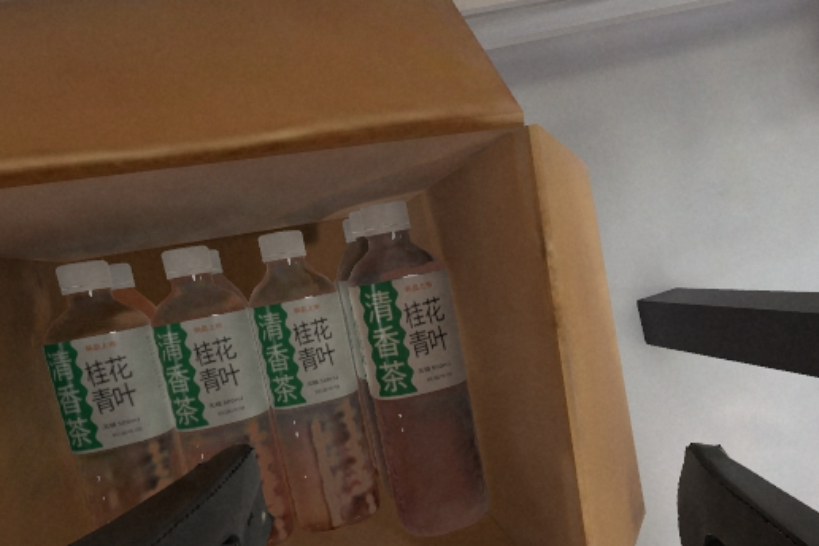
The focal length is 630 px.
gap fingertips the spot at pixel (x=467, y=410) ... 28 centimeters
the tea bottle at (x=316, y=342) horizontal side vs hand ... Left
tool tip to the tea bottle at (x=316, y=342) along axis ... 27 centimeters
